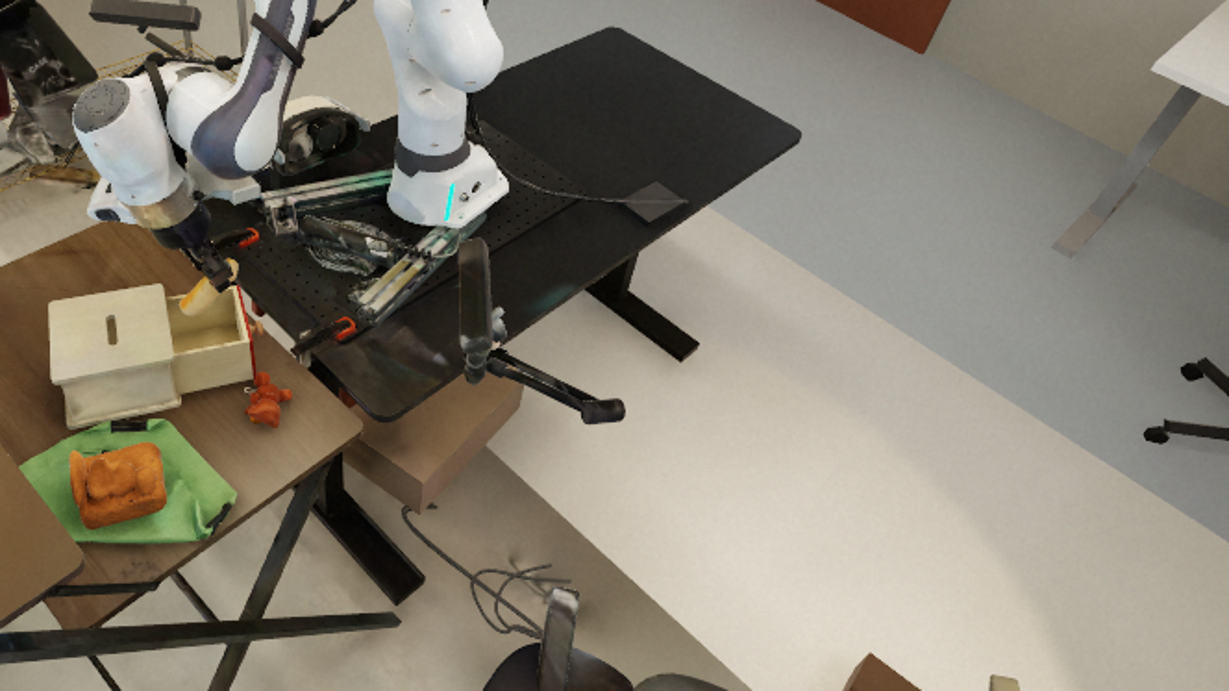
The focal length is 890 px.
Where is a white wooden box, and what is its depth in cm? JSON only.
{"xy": [139, 339], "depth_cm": 122.5}
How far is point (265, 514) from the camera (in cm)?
195.2
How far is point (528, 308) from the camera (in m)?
1.500
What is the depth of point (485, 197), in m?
1.593
